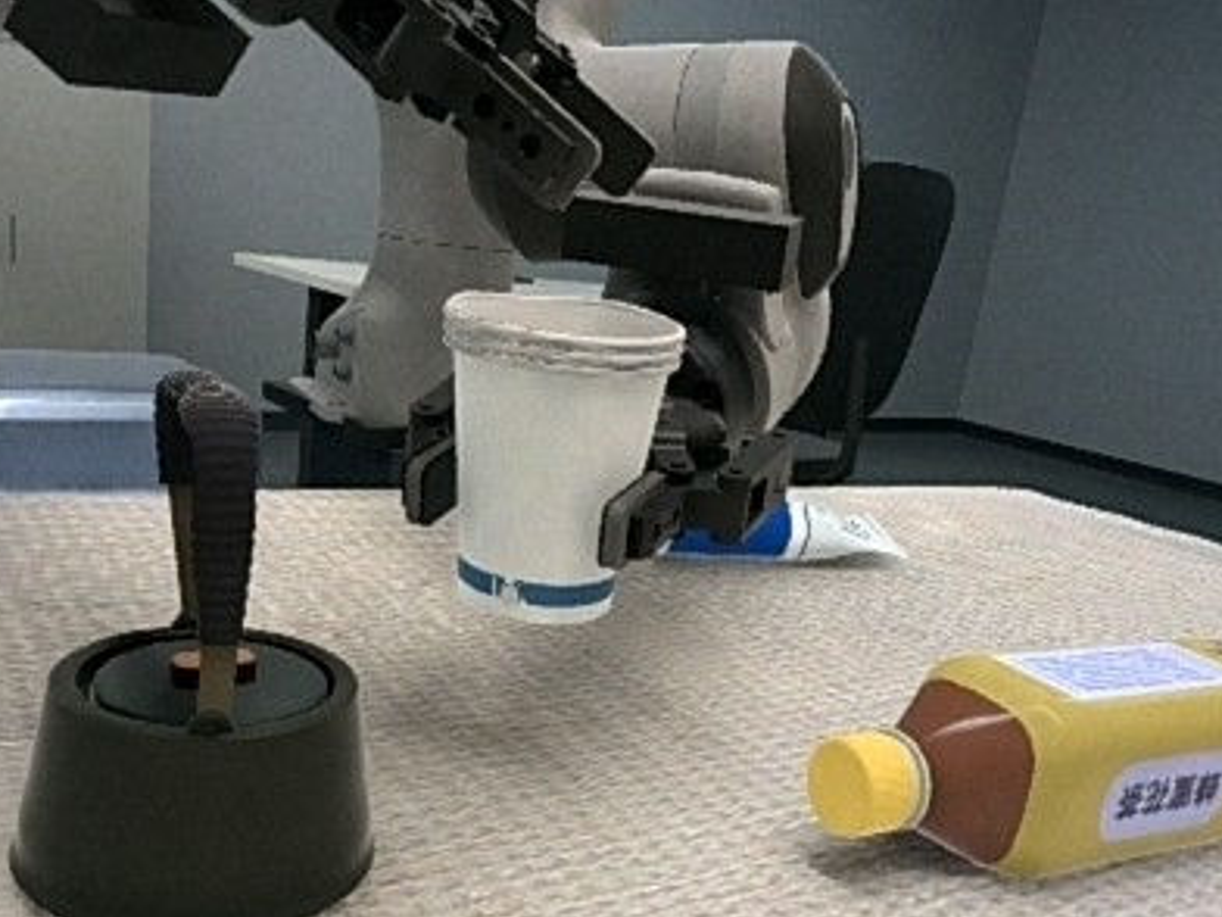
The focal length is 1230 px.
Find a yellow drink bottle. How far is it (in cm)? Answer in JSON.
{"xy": [1211, 731], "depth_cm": 40.2}
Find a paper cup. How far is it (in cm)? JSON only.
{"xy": [575, 316], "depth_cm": 41.7}
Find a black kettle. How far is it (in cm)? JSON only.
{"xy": [241, 849], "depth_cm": 30.1}
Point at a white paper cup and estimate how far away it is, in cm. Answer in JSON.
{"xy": [531, 500], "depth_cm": 37.9}
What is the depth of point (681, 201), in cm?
49.6
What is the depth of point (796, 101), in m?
0.523
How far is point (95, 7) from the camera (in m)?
0.351
